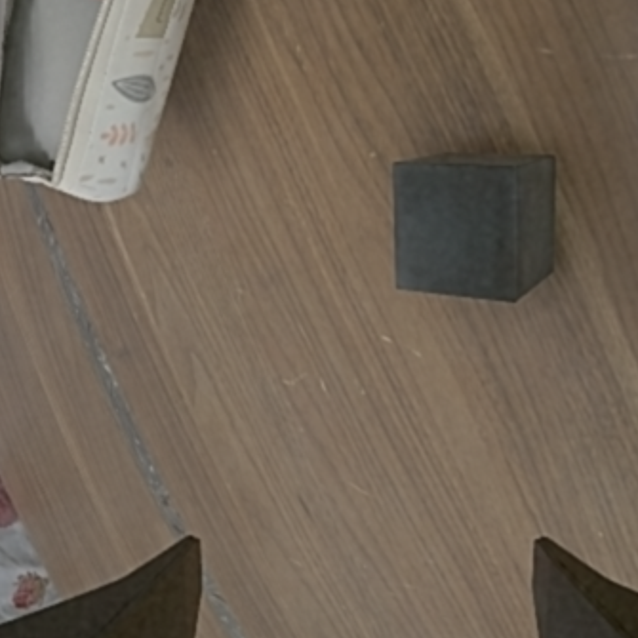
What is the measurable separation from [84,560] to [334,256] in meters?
0.43

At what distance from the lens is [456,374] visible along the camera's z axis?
351 millimetres

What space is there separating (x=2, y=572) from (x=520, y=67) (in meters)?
0.66

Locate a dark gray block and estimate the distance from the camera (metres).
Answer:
(450,244), 0.275 metres

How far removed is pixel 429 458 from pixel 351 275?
105 millimetres

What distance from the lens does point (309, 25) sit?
13.50 inches

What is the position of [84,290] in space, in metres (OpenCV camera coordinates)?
(-0.171, -0.017, 0.509)

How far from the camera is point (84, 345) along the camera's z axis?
1.731ft

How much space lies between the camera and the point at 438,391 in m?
0.36

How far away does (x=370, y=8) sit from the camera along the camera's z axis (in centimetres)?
32.1

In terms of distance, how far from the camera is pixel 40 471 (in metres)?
0.63

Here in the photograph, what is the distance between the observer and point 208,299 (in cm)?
43.5

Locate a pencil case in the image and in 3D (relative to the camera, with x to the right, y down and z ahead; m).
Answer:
[25,111], at (-0.143, -0.095, 0.317)

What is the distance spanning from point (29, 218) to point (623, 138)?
43.9 cm

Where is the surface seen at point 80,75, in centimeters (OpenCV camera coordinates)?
(-9.9, -9.7, 27.2)

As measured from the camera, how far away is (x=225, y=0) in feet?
1.21
